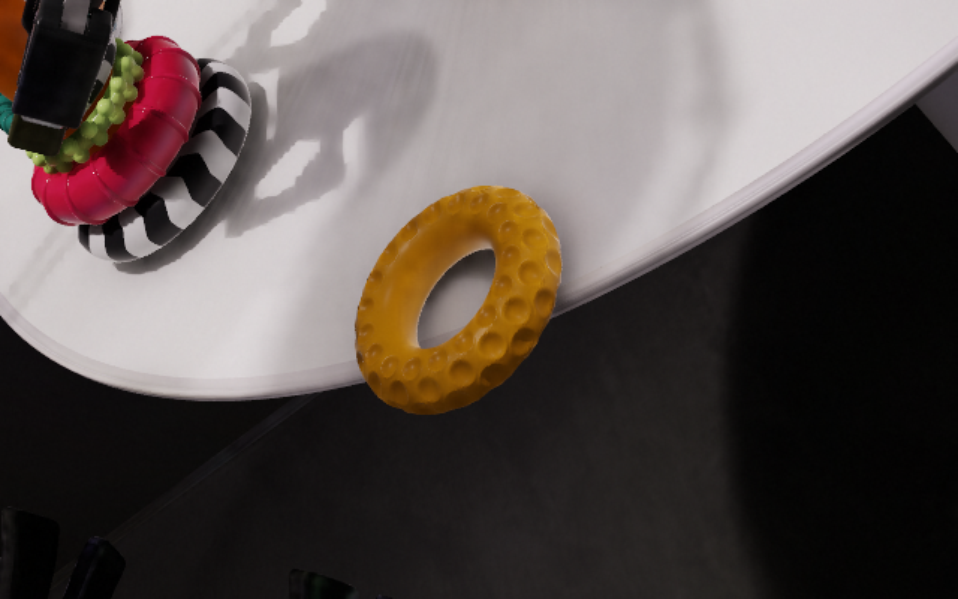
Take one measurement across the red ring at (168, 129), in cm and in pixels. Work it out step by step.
Physical size ≈ 9.5 cm
Opposite edges: (60, 224), (187, 51)
Size in pixels = sqrt((187 - 60)^2 + (224 - 51)^2) = 215 px
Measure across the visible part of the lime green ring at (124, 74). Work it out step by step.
Physical size ≈ 6.6 cm
Opposite edges: (46, 172), (139, 53)
Size in pixels = sqrt((139 - 46)^2 + (172 - 53)^2) = 151 px
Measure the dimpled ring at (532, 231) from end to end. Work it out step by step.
Physical size ≈ 8.7 cm
Opposite edges: (376, 395), (538, 205)
Size in pixels = sqrt((538 - 376)^2 + (395 - 205)^2) = 250 px
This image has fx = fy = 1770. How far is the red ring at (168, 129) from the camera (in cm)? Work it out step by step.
Distance = focal length * physical size / size in pixels = 1770 * 9.5 / 215 = 78.2 cm
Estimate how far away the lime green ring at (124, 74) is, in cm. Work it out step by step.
Distance = focal length * physical size / size in pixels = 1770 * 6.6 / 151 = 77.4 cm
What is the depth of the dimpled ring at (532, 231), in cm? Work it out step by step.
Distance = focal length * physical size / size in pixels = 1770 * 8.7 / 250 = 61.6 cm
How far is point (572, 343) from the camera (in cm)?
222.5
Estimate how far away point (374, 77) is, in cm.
75.2
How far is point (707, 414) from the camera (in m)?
2.017
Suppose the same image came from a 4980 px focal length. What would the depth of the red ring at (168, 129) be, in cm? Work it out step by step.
Distance = focal length * physical size / size in pixels = 4980 * 9.5 / 215 = 220.0 cm
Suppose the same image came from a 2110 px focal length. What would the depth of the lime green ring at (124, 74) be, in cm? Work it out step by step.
Distance = focal length * physical size / size in pixels = 2110 * 6.6 / 151 = 92.2 cm
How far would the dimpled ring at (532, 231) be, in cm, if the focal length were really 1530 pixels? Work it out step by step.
Distance = focal length * physical size / size in pixels = 1530 * 8.7 / 250 = 53.2 cm
